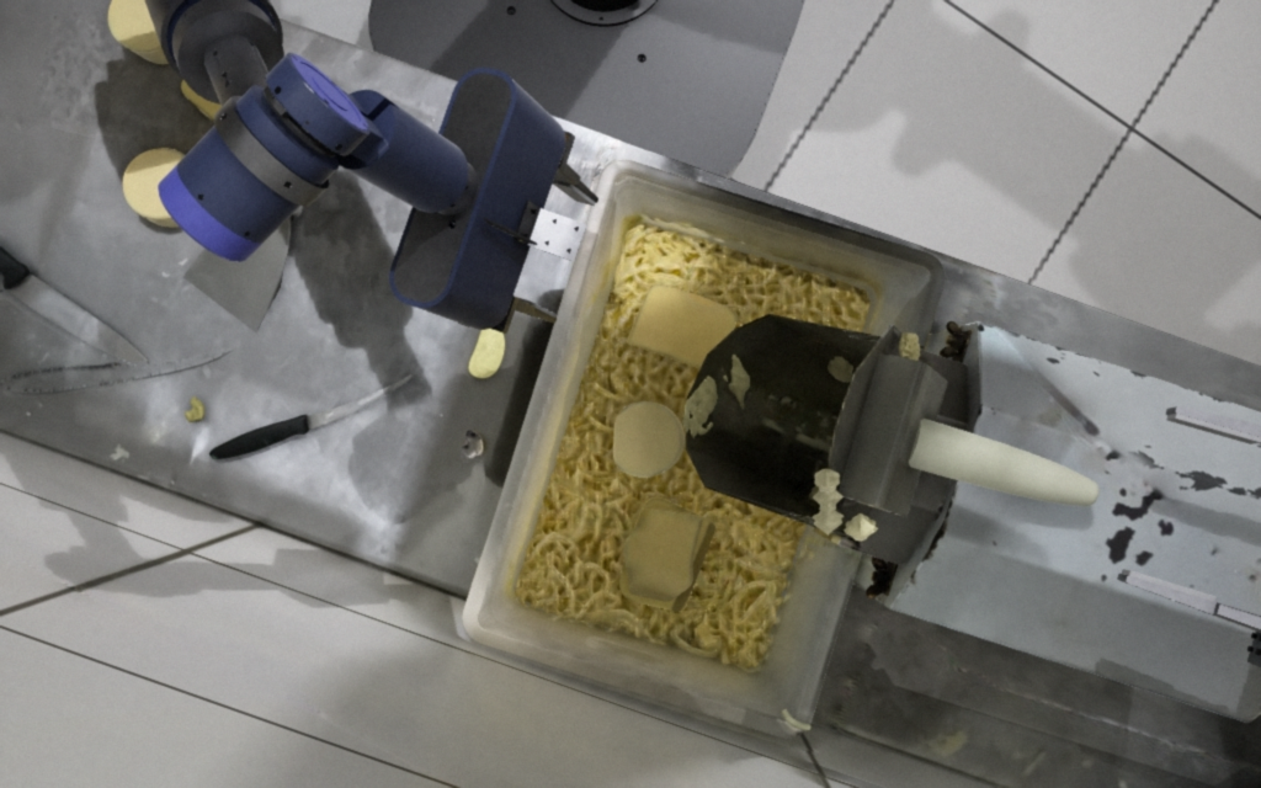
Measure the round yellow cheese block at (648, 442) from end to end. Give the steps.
Physical size ≈ 7.1 cm
Endpoints: (648, 401), (648, 476)
Apparent size = 476 − 401 = 75 px
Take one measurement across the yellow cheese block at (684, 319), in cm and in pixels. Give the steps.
Physical size ≈ 6.7 cm
Endpoints: (671, 359), (694, 294)
Apparent size = √((694 − 671)² + (359 − 294)²) = 69 px
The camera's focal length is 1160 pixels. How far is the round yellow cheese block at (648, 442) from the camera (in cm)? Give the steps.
Depth = focal length × physical size ÷ apparent size = 1160 × 7.1 ÷ 75 = 109.8 cm
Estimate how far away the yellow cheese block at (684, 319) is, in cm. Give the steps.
Depth = focal length × physical size ÷ apparent size = 1160 × 6.7 ÷ 69 = 112.6 cm
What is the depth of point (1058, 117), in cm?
206.9
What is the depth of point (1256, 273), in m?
2.081
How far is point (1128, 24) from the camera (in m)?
2.077
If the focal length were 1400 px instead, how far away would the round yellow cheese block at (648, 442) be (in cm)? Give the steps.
Depth = focal length × physical size ÷ apparent size = 1400 × 7.1 ÷ 75 = 132.5 cm
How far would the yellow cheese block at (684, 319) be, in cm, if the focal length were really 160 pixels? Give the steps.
Depth = focal length × physical size ÷ apparent size = 160 × 6.7 ÷ 69 = 15.5 cm
